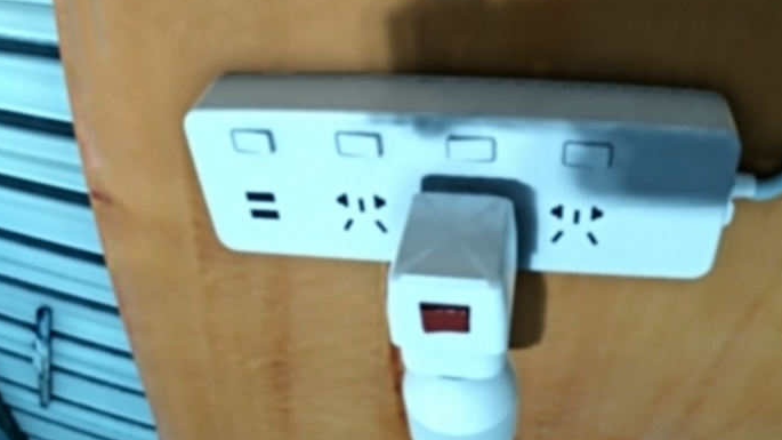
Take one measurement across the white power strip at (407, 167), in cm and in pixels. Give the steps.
Physical span: about 22.3 cm
Edges: (193, 155), (755, 187)
Span in pixels = sqrt((755 - 193)^2 + (187 - 155)^2) = 563 px
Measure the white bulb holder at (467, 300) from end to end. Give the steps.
Physical span: about 6.6 cm
Edges: (443, 375), (458, 191)
Span in pixels = sqrt((458 - 443)^2 + (375 - 191)^2) = 185 px
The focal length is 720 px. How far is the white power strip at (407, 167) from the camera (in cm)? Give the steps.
Depth = focal length * physical span / span in pixels = 720 * 22.3 / 563 = 28.5 cm
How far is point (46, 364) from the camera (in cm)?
43.5
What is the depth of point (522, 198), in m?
0.269
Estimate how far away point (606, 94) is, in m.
0.260
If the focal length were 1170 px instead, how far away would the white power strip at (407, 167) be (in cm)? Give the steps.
Depth = focal length * physical span / span in pixels = 1170 * 22.3 / 563 = 46.3 cm
